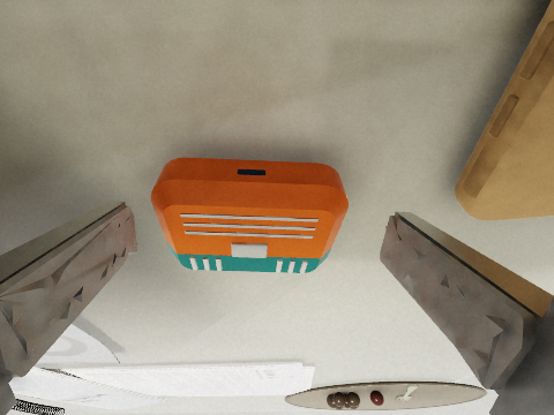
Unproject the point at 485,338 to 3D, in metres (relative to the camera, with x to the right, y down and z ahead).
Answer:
(0.033, 0.021, 0.043)

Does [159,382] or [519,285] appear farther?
[159,382]

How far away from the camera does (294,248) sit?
0.084 metres

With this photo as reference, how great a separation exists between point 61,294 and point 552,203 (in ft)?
0.447

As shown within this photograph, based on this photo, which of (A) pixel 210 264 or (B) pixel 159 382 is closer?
(A) pixel 210 264

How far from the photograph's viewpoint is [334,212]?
0.072m

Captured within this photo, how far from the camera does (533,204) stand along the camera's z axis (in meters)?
0.087

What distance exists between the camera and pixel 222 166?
2.85 inches

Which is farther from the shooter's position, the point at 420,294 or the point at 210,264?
the point at 210,264

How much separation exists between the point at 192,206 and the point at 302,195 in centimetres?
3.1

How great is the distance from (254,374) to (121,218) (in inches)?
12.31

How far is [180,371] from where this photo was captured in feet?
0.957

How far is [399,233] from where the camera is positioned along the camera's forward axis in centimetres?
6.7

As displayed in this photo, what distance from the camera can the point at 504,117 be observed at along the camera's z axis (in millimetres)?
68

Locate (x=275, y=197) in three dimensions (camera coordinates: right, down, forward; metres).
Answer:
(-0.001, -0.003, 0.069)

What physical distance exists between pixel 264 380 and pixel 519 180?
1.192 feet

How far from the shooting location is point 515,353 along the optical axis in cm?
3.8
